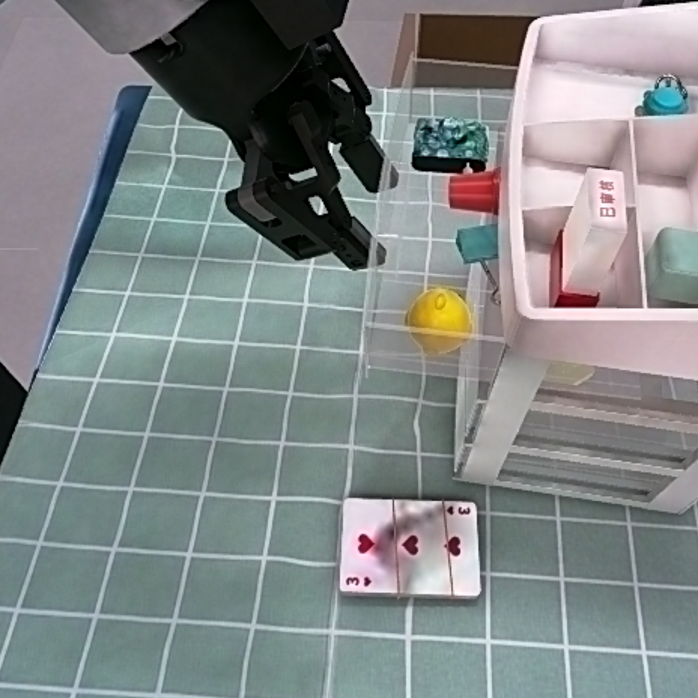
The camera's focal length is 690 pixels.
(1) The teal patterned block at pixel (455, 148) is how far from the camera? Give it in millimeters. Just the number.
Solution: 418
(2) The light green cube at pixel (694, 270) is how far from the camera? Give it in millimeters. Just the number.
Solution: 294
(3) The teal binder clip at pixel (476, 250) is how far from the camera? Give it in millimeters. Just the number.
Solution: 394
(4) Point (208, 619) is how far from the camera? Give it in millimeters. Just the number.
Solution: 428
